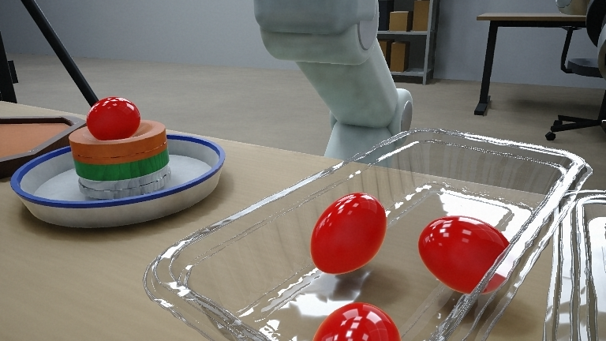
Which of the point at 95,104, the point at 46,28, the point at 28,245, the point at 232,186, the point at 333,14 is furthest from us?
the point at 46,28

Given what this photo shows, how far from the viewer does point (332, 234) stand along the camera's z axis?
0.18 metres

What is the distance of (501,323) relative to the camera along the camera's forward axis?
16.5cm

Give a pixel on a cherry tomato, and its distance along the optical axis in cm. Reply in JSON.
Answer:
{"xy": [337, 248], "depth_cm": 17.6}

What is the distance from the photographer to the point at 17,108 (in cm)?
50.6

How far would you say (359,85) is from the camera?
947 millimetres

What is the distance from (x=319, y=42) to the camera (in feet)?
2.63

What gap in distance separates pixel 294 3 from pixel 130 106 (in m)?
0.57

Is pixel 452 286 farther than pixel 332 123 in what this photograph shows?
No

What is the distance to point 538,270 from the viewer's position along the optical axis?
0.645 feet

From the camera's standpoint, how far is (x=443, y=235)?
0.17 meters

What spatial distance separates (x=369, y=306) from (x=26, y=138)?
35.1 centimetres

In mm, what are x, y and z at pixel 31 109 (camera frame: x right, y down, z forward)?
(-306, -69, 502)

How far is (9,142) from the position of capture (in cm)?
35.9

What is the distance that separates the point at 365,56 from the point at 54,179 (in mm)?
656

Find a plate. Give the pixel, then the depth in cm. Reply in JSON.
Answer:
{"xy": [43, 186], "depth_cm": 28.3}

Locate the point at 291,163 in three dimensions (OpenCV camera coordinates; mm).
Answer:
(-8, -6, 329)

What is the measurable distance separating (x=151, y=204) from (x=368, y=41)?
67.9 centimetres

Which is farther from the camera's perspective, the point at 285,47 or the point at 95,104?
the point at 285,47
